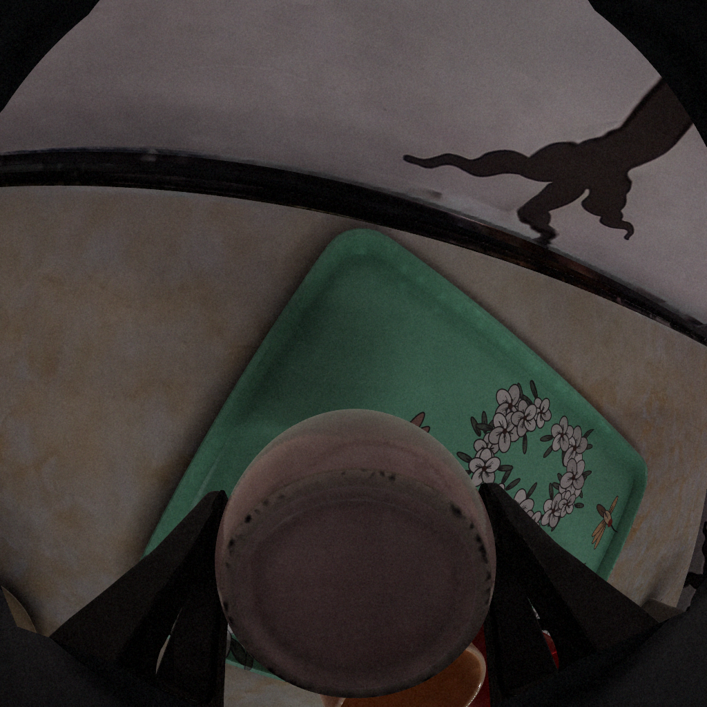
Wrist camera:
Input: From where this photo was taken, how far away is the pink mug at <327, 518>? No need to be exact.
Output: From the lens, the pink mug at <327, 518> is about 6 cm away.
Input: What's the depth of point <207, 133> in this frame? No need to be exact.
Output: The depth of point <207, 133> is 22 cm.
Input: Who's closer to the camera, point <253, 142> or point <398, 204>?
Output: Between point <253, 142> and point <398, 204>, the one closer to the camera is point <253, 142>.
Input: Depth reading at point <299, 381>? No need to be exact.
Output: Measured from the camera, point <299, 381> is 22 cm away.
